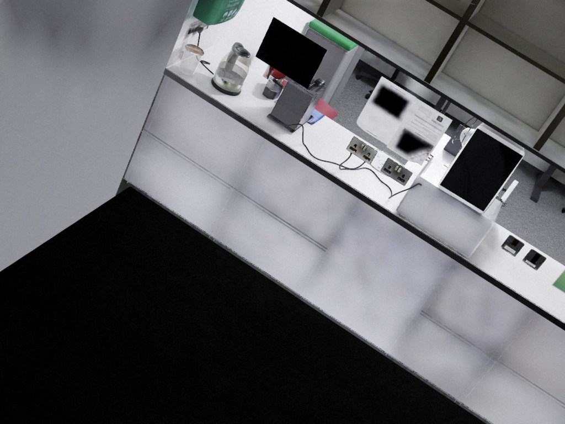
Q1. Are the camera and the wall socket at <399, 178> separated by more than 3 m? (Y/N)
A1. Y.

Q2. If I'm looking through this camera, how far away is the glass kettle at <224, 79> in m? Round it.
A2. 4.3 m.

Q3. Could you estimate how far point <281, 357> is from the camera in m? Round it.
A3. 4.3 m.

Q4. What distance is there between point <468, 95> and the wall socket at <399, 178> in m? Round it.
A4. 0.5 m.

